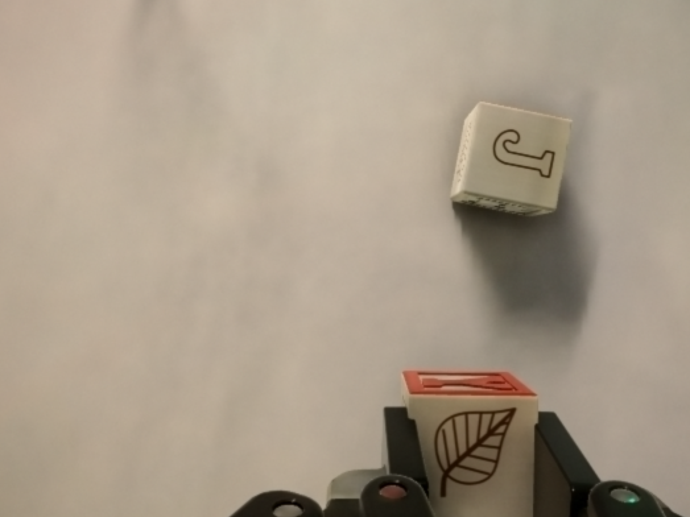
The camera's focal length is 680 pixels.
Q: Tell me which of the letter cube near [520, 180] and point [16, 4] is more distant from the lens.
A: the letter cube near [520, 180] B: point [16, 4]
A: B
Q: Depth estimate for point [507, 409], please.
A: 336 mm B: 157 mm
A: B
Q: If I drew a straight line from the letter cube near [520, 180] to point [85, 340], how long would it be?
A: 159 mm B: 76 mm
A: A
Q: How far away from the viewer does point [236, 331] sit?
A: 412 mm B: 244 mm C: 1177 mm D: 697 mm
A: B
